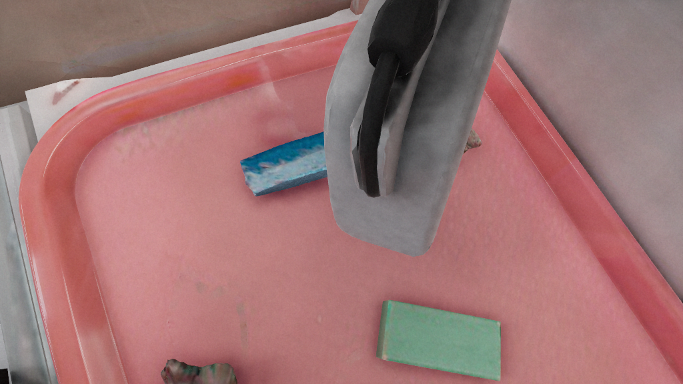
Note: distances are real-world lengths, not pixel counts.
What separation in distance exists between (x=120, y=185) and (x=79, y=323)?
7.3 centimetres

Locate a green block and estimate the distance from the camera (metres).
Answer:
(399, 331), 0.180 metres

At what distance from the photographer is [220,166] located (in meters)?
0.210

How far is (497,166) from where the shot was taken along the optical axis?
23.8 cm

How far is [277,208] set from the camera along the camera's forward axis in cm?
20.7

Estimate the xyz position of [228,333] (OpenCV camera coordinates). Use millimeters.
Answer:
(-57, 72, 181)

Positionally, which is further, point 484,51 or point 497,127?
point 497,127

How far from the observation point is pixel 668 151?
7.33 inches

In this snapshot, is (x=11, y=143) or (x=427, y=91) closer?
(x=427, y=91)

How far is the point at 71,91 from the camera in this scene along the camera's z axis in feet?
0.722

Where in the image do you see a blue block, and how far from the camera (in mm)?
(307, 153), 201 mm

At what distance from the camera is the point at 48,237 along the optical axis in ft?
0.557

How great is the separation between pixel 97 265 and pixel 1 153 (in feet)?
0.278

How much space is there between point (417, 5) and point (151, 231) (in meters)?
0.182

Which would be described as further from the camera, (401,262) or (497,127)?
(497,127)

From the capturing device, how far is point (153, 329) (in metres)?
0.177

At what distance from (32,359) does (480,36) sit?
0.731ft

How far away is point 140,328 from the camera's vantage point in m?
0.176

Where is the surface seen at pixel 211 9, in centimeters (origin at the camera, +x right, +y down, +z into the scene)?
(-8.7, -12.2, 23.8)
